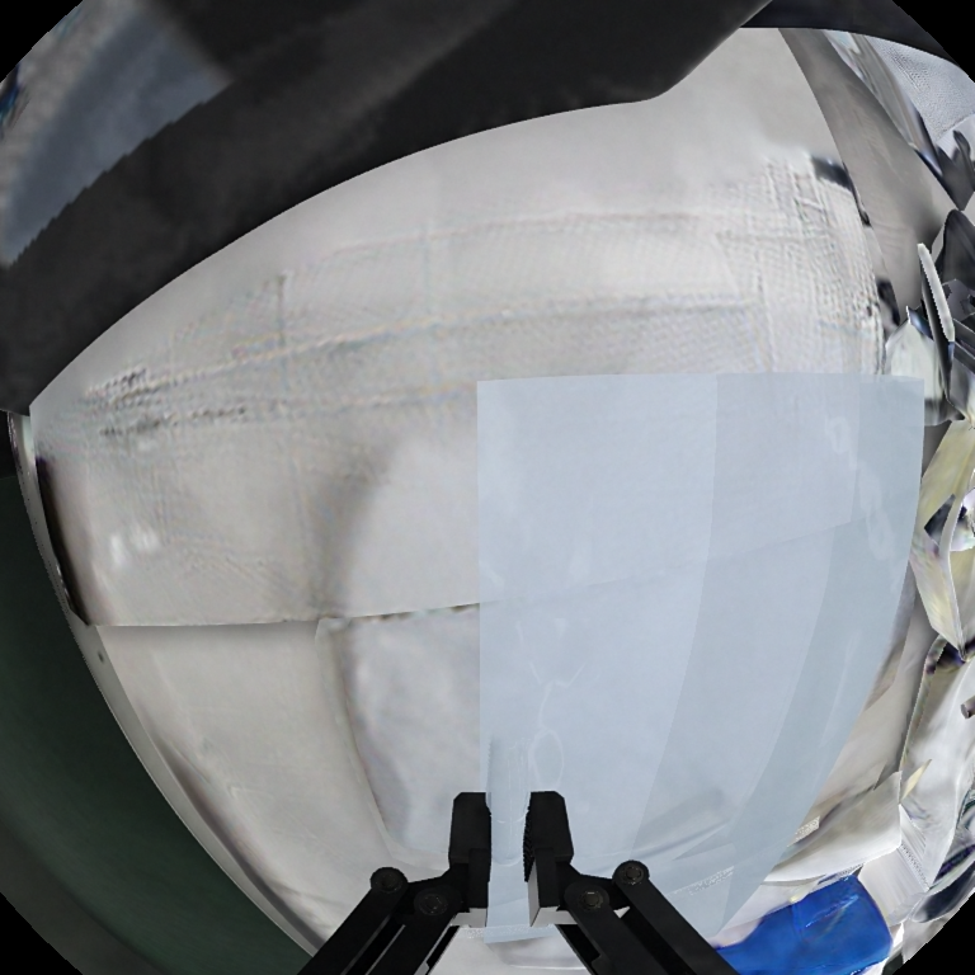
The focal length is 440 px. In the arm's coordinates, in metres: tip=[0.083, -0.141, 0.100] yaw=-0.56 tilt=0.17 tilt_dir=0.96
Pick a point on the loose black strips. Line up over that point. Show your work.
Loose black strips: pixel (937, 307)
Spot straight below the gripper: (502, 730)
Offset right in the picture: about 0.107 m
Offset up in the picture: about 0.124 m
Picture right, in the arm's axes = (cos(yaw), sin(yaw)) = (cos(-0.56), sin(-0.56)) = (0.847, -0.531)
Picture up, in the arm's axes = (-sin(yaw), cos(yaw)) = (0.531, 0.847)
Move = offset right * picture right + offset up * picture up = 0.107 * (0.847, -0.531) + 0.124 * (0.531, 0.847) = (0.156, 0.048) m
Target = tip + move = (0.083, -0.141) + (0.156, 0.048) = (0.239, -0.093) m
Length of the move = sqrt(0.156^2 + 0.048^2) = 0.163 m
Already lined up (within 0.02 m)? 0.163 >= 0.02, so no
